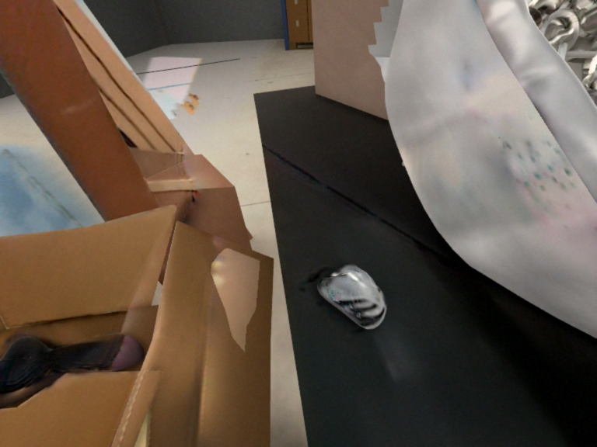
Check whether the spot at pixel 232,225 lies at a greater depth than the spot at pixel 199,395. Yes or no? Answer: Yes.
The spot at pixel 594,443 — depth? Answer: About 5.3 inches.
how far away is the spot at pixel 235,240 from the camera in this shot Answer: About 42.8 inches.
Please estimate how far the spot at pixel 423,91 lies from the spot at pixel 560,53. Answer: About 4.5 inches.
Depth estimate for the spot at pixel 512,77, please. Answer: About 5.9 inches.
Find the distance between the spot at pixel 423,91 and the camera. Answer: About 7.6 inches.
